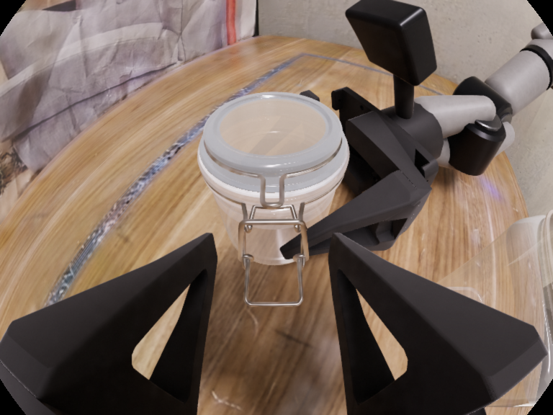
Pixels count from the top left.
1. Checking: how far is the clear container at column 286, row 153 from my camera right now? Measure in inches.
Around 3.5 in
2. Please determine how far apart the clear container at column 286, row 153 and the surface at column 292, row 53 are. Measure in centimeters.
Around 52.0 cm
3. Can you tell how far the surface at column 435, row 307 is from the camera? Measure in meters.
Around 0.030 m
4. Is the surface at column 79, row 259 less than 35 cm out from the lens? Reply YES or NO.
YES
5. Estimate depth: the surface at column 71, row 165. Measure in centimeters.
Around 23.3 cm
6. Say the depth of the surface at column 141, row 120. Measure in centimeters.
Around 28.4 cm
